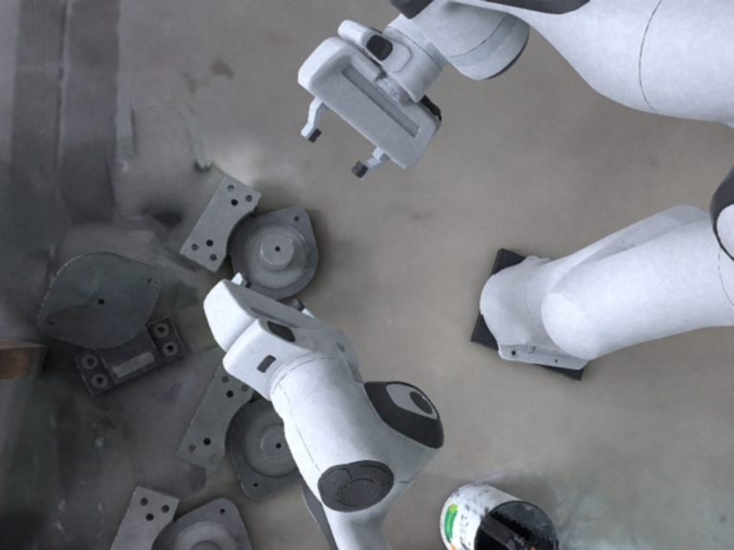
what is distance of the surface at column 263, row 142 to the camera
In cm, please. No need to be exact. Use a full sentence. The distance from the camera to the surface at column 263, row 142 is 109 cm.
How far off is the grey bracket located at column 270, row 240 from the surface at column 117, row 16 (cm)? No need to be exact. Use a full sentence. The distance separating the surface at column 117, row 16 and the grey bracket located at column 270, row 240 is roughly 46 cm.
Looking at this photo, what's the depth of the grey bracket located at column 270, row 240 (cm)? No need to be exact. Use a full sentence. The depth of the grey bracket located at column 270, row 240 is 99 cm.
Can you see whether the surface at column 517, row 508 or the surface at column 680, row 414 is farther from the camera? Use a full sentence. Looking at the surface at column 517, row 508 and the surface at column 680, row 414, the one further back is the surface at column 680, row 414.
